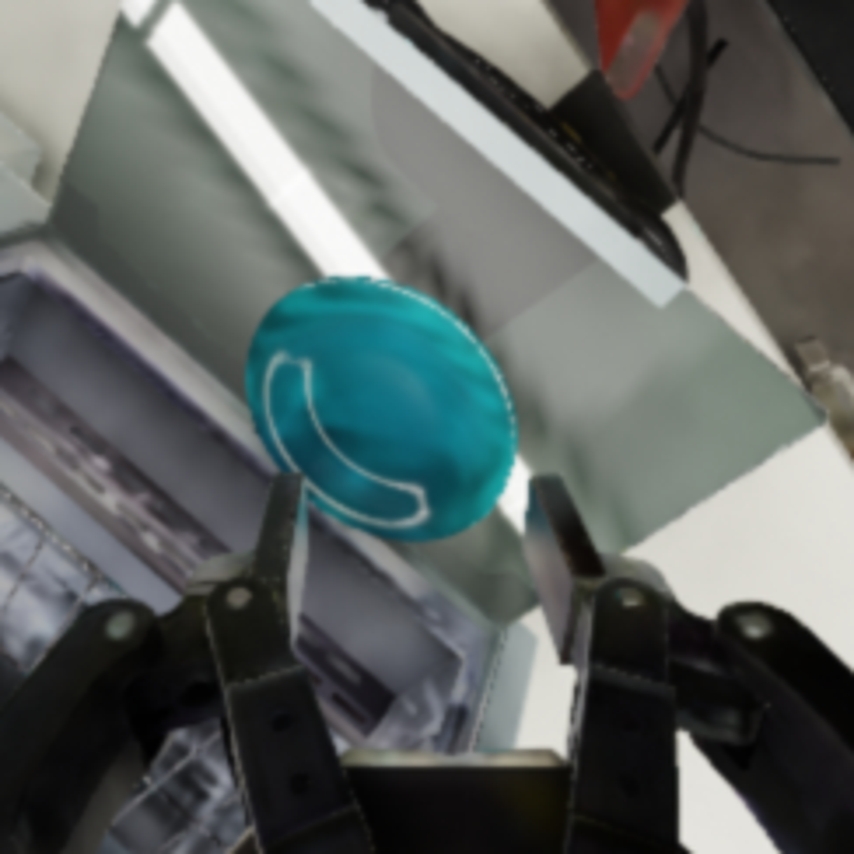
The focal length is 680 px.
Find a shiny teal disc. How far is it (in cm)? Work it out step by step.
Location: (334, 348)
Endpoints: (277, 301), (489, 514)
Size in the image = √((489 − 277)² + (514 − 301)²) = 301 px
True size ≈ 10.3 cm
Depth = focal length × true size / size in the image = 680 × 10.3 / 301 = 23.3 cm
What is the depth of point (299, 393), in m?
0.25
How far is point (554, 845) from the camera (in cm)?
8.1
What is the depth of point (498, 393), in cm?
21.3
